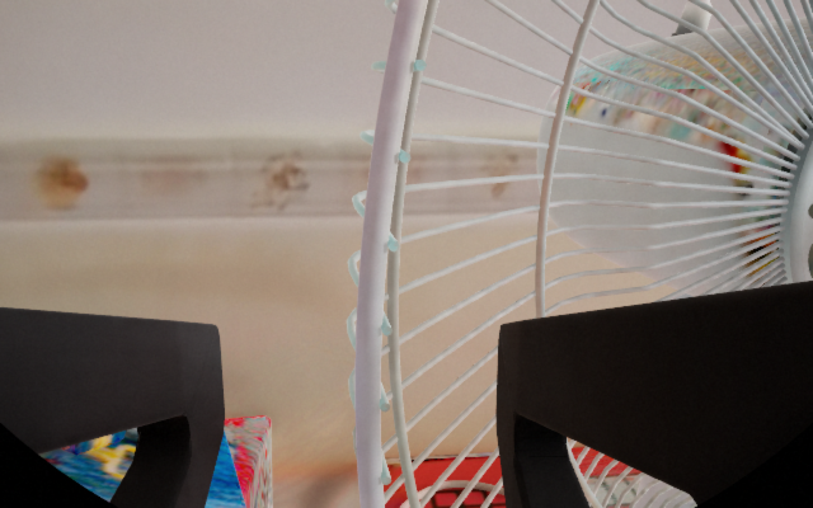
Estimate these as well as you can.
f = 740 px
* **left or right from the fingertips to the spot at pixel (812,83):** right
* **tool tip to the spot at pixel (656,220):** 8 in
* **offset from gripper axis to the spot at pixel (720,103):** 4 in to the right, 1 in up
